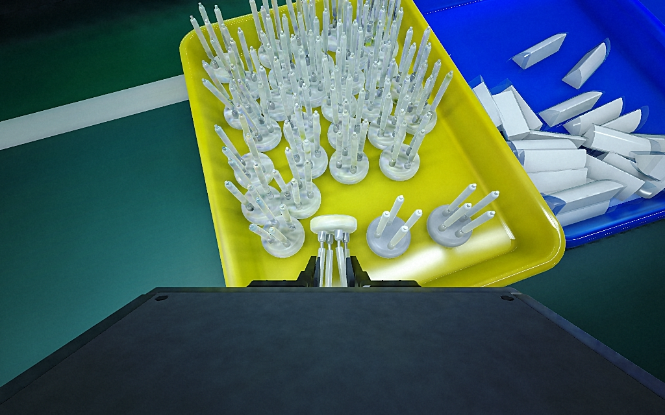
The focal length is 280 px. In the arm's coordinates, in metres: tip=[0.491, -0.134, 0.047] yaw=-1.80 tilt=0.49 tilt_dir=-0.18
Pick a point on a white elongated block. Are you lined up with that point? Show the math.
White elongated block: at (490, 108)
Where the gripper would land: (334, 271)
Error right in the picture ≈ 0.160 m
Error up in the picture ≈ 0.164 m
Picture right, in the arm's axes = (cos(yaw), sin(yaw)) = (cos(-1.80), sin(-1.80)) = (-0.227, -0.974)
Picture up, in the arm's axes = (-sin(yaw), cos(yaw)) = (0.974, -0.227)
Move = error right · picture right + error up · picture up = 0.160 · (-0.227, -0.974) + 0.164 · (0.974, -0.227) = (0.123, -0.193) m
New position = tip + move = (0.491, -0.134) + (0.123, -0.193) = (0.614, -0.327) m
Length of the move = √(0.123² + (-0.193)²) = 0.229 m
Lined up (within 0.02 m)? 0.229 ≥ 0.02, so no
